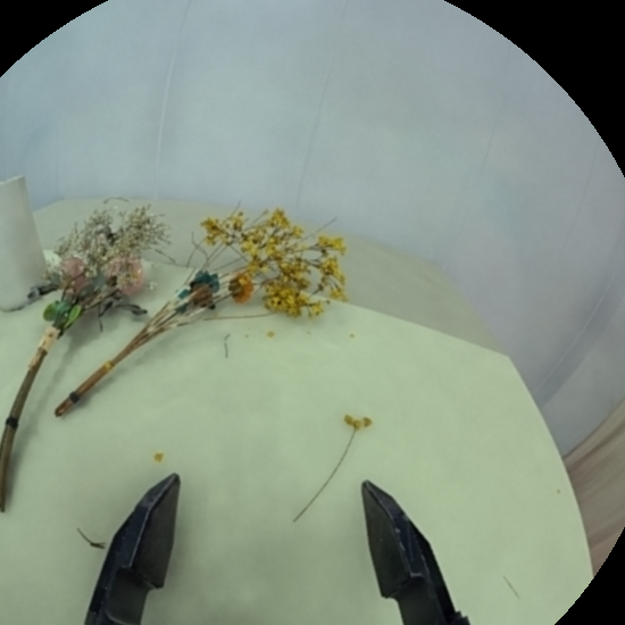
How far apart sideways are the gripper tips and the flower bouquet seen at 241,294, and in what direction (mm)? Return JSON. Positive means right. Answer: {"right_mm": -30}
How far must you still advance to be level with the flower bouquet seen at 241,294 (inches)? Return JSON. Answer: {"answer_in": 7.2}
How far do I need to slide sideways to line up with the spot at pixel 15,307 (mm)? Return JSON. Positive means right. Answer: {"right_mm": -281}
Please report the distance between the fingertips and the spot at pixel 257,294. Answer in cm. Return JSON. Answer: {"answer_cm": 22.0}
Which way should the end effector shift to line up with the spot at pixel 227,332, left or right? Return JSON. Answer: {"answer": "left"}
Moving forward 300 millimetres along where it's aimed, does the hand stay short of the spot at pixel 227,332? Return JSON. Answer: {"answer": false}
